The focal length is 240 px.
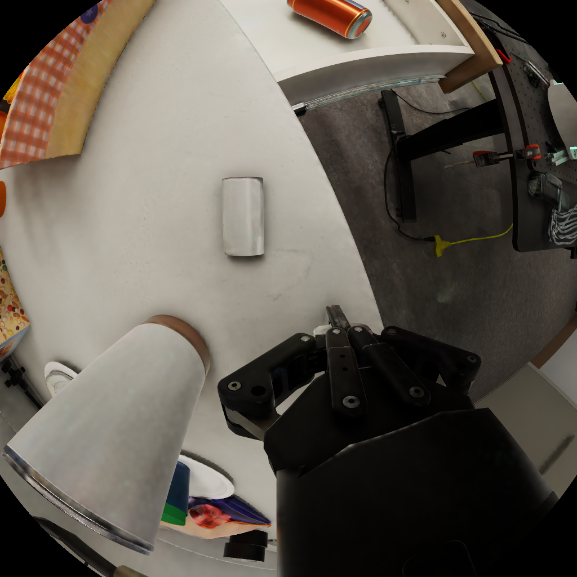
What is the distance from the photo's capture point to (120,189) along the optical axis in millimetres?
147

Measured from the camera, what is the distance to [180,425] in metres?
0.112

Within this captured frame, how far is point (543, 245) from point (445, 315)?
0.972 metres

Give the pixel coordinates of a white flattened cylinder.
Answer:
(242, 208)

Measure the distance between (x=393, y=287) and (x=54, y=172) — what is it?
1.226m

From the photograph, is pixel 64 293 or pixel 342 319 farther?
pixel 64 293

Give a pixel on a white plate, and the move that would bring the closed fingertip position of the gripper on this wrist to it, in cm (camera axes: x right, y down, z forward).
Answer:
(204, 488), offset (-17.9, 32.8, 11.8)

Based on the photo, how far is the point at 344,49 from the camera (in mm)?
221

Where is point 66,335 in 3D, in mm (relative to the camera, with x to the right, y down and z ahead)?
(-269, 57, 194)

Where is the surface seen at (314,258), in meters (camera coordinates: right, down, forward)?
(0.019, -0.022, 0.168)

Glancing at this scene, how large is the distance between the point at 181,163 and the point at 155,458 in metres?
0.184

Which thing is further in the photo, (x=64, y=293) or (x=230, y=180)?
(x=64, y=293)

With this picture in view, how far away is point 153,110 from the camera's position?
0.417 ft

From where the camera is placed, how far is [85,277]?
0.171 m

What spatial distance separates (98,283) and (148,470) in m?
0.177

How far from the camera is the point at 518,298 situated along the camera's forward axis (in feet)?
3.692

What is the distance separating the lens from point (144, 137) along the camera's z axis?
0.441 ft

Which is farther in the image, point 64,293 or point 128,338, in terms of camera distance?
point 64,293

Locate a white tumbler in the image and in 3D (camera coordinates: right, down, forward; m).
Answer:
(136,398), at (-0.077, 0.055, 0.094)

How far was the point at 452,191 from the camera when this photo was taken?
3.047 feet
